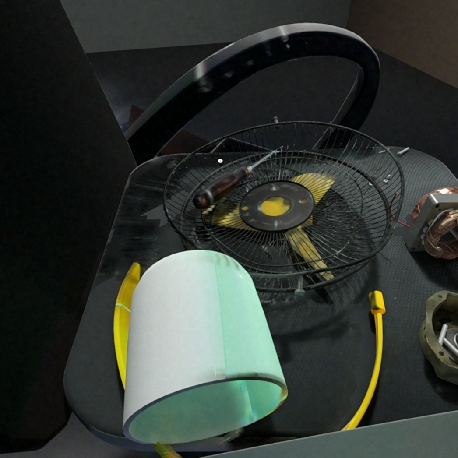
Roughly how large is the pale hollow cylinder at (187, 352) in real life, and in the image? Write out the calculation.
Real span ≈ 15.2 cm
Endpoints: (159, 261), (213, 436)
Span in the image = sqrt((213 - 159)^2 + (436 - 261)^2) = 183 px
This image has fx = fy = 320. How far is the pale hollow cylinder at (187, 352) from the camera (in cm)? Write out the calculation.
Distance from the camera = focal length * real span / span in the image = 320 * 15.2 / 183 = 26.6 cm
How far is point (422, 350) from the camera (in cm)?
32.1
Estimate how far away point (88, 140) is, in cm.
40.9
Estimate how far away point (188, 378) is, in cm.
18.0
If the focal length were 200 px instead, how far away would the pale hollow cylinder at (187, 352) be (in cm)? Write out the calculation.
Distance from the camera = focal length * real span / span in the image = 200 * 15.2 / 183 = 16.6 cm
